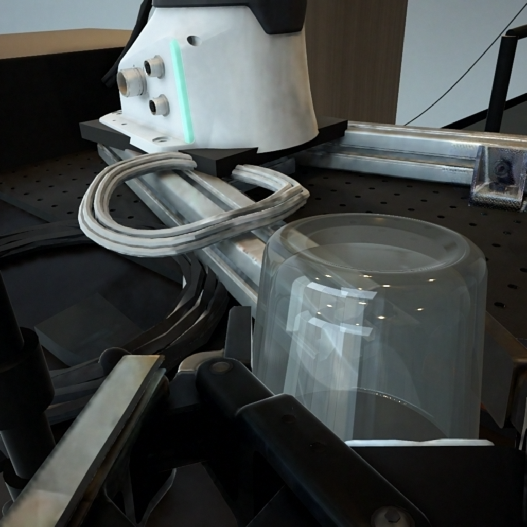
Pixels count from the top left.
Query: Am I, at my fingertips, closer than 200 millimetres to the grey cable coil @ x=134, y=241?
Result: yes
